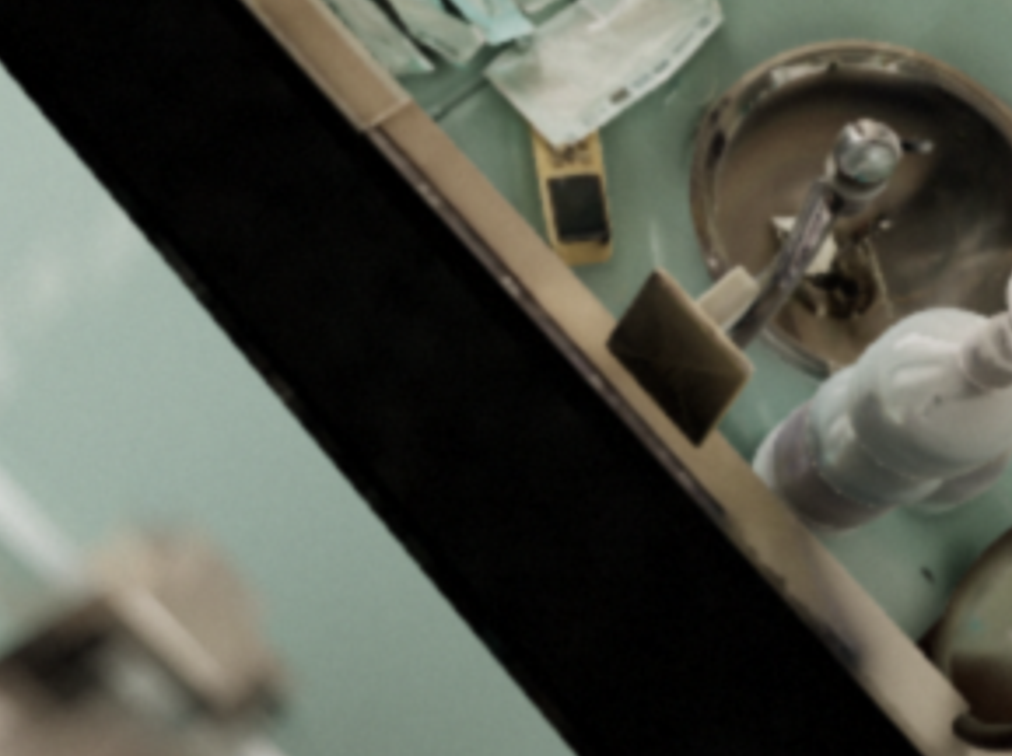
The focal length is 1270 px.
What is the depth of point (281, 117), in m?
1.759
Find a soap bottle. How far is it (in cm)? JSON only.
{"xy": [926, 432], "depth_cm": 61.8}
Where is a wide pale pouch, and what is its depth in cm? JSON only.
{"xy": [597, 85], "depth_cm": 90.8}
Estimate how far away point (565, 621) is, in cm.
155.7
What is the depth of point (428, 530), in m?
1.576
